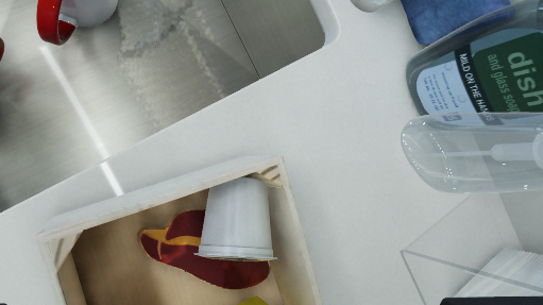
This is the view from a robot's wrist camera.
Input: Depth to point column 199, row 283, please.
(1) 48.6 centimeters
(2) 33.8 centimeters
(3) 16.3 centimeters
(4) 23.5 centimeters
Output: (4)
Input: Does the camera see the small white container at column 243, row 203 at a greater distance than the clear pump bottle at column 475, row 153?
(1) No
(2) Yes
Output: (1)
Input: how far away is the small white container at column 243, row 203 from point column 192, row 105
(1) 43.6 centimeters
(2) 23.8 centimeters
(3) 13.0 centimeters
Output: (2)
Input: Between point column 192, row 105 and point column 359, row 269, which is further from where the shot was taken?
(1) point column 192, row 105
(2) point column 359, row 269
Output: (1)
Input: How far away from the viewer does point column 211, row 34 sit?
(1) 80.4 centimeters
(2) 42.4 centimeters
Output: (2)
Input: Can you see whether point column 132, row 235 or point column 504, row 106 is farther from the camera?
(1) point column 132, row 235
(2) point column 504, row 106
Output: (2)
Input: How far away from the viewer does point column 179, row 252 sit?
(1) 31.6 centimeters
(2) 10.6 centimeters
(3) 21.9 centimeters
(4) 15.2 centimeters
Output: (3)
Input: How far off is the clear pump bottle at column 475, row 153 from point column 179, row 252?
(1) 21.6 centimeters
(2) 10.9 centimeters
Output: (1)
